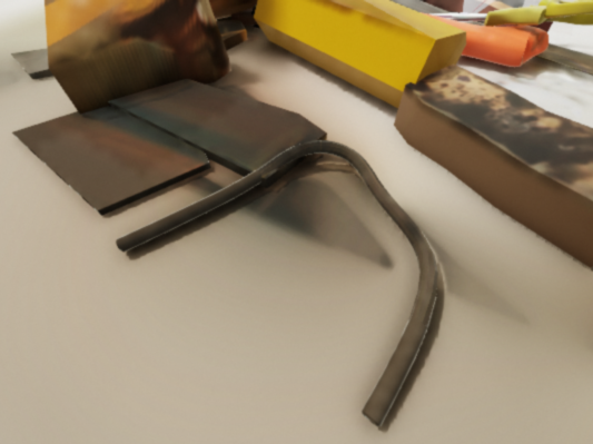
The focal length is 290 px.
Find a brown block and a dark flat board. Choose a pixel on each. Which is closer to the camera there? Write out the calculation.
Brown block: pixel (535, 177), depth: about 12.7 cm
Dark flat board: pixel (137, 153), depth: about 17.9 cm
Depths: 12.7 < 17.9
Answer: brown block
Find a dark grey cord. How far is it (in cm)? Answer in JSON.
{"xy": [416, 319], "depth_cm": 11.0}
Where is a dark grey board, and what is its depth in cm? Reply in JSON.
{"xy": [228, 129], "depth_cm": 18.5}
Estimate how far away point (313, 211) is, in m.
0.153
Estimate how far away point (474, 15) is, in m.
0.243
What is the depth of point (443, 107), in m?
0.155
